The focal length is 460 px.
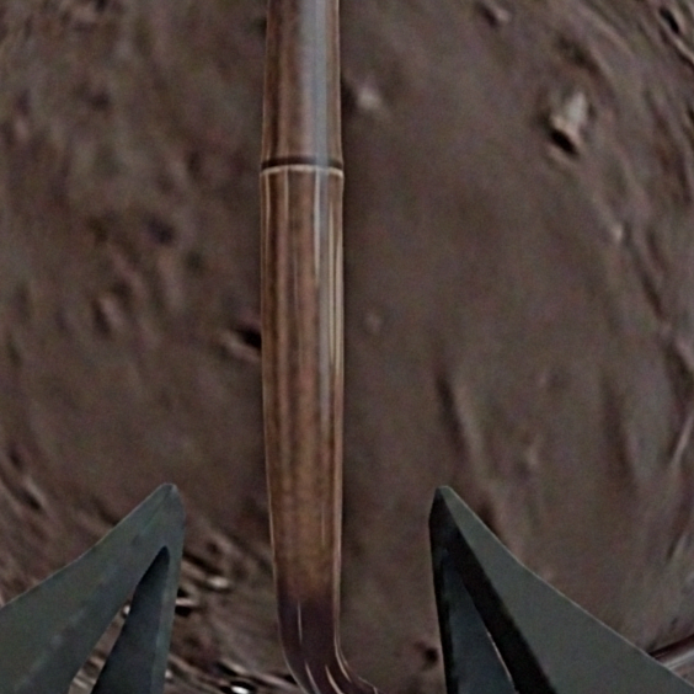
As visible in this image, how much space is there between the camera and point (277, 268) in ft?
0.367

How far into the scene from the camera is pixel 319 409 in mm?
118

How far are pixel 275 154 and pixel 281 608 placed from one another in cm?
13.7

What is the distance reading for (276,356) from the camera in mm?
116

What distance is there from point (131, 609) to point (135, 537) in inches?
0.99

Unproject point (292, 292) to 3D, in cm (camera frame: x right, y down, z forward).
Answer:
(-1.3, -1.3, 11.2)

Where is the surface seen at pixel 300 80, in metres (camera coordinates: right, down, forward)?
(-0.011, -0.067, 0.102)

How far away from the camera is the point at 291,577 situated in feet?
0.419

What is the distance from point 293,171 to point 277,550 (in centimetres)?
10.7

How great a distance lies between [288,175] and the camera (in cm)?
10.6

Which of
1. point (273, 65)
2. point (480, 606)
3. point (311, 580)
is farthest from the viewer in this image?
point (311, 580)

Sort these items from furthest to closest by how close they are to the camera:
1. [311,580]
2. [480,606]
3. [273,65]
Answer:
[311,580]
[273,65]
[480,606]

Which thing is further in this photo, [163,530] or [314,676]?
[314,676]

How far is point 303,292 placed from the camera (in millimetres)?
112

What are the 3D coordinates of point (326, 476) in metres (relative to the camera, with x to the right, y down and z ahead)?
(-0.005, 0.036, 0.123)

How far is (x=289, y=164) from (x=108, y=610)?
0.342 feet

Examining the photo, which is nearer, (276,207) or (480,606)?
(480,606)

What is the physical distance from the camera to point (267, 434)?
124 millimetres

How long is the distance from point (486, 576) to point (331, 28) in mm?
133

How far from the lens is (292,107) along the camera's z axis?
0.340 feet

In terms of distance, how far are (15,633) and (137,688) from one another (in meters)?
0.043

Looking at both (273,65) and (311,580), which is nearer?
(273,65)

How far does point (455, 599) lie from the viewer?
90mm
